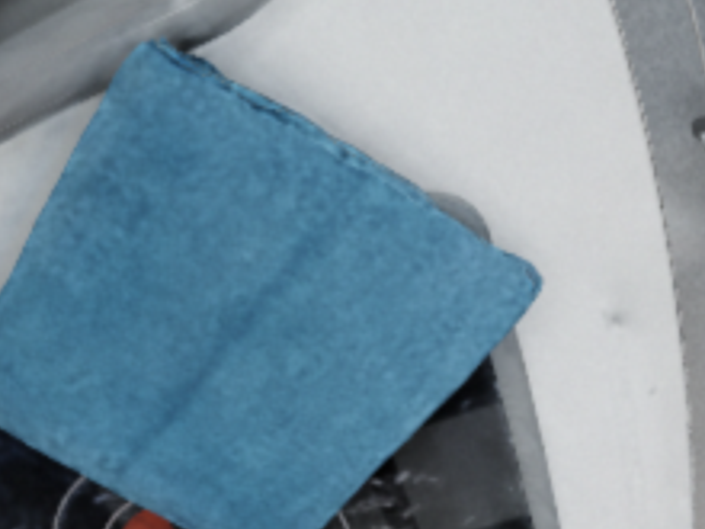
> Guess how far pixel [161, 238] is from the lens. Report lengths in centimeters.
16.1
> The blue folded cloth at [235, 319] is how far from the camera (centimeters)?
16.8
> the depth at pixel [65, 450] (centimeters)?
17.9
